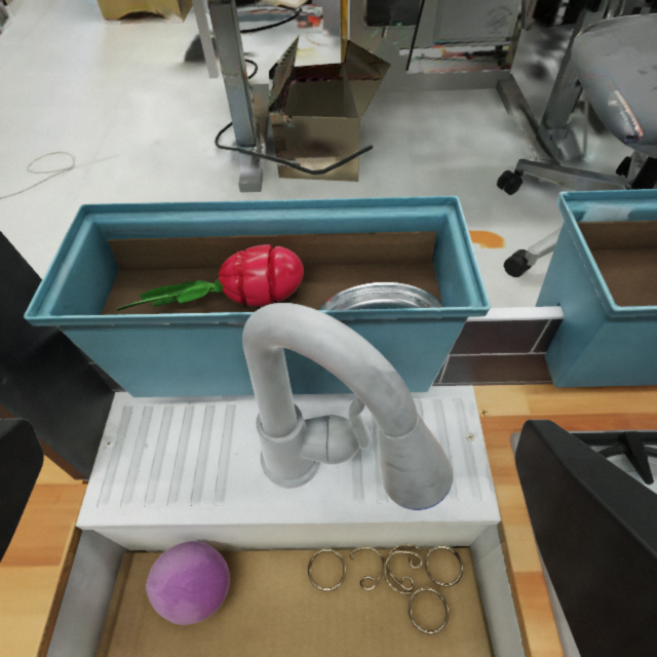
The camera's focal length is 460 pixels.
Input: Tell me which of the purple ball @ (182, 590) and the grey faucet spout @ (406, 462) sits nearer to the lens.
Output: the grey faucet spout
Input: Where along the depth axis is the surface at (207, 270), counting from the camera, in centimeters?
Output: 34.2 centimeters
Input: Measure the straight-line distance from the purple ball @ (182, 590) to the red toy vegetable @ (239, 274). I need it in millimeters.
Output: 259 millimeters
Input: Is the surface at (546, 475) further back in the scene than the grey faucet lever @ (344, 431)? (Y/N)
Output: N
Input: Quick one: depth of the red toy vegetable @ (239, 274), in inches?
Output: 11.8 inches
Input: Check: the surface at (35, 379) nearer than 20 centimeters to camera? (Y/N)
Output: N
